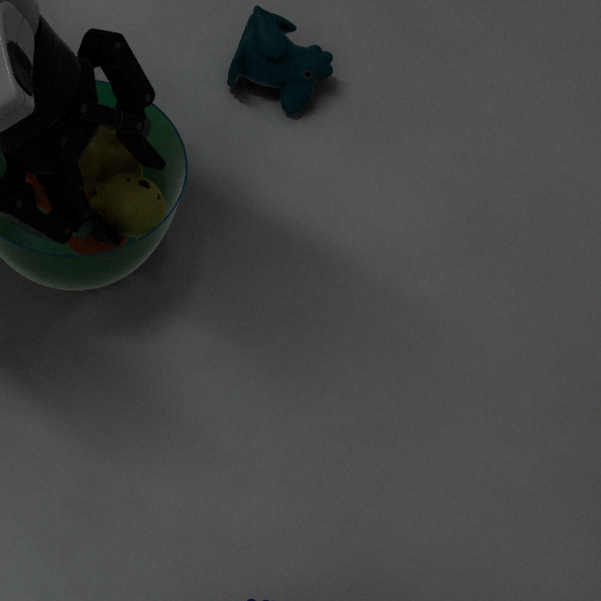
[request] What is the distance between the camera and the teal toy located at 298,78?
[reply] Looks like 114.9cm.
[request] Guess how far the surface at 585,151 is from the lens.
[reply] 117.5cm.
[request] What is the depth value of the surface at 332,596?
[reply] About 95.2cm.
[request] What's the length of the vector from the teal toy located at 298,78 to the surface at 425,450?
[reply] Roughly 31.0cm.
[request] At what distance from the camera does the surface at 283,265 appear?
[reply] About 108.7cm.
